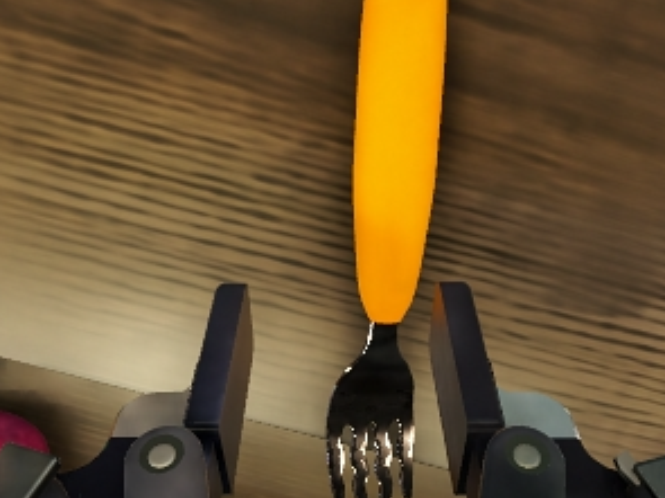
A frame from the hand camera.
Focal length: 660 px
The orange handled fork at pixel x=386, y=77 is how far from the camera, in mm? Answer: 153 mm.
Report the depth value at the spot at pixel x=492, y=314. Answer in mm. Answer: 182 mm.
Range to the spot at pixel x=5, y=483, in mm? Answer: 95 mm.
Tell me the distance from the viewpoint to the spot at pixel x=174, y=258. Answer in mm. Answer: 178 mm.
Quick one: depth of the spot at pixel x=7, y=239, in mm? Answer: 176 mm.
